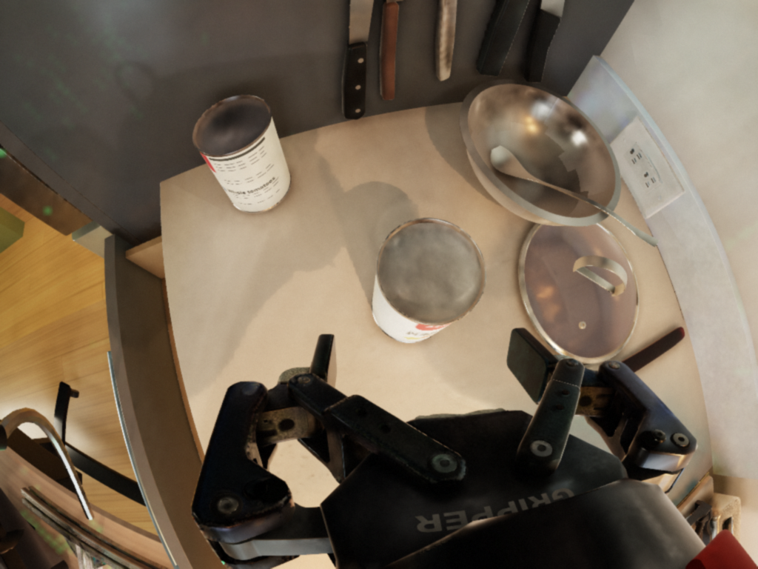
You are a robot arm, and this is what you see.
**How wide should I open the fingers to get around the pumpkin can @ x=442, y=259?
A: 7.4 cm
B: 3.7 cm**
A: 7.4 cm

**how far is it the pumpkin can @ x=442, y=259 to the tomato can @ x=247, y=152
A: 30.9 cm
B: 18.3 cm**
B: 18.3 cm

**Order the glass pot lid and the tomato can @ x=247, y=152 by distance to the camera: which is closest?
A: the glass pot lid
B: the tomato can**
B: the tomato can

